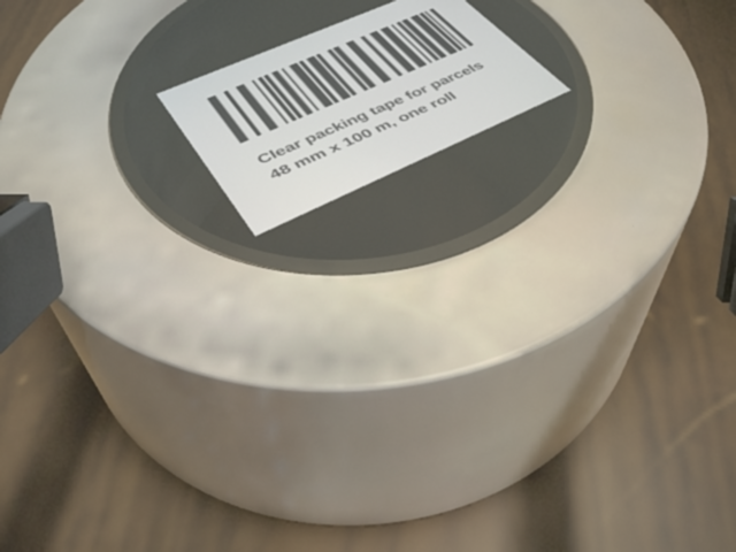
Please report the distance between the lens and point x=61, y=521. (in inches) The camera is 6 inches from point x=61, y=521.
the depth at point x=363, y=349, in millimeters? Maybe 109 millimeters.
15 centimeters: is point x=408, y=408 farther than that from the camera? no
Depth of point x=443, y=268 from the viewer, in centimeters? About 12 centimeters from the camera.
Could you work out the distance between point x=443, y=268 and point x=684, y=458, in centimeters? ~7 centimeters
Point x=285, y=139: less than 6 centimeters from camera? no
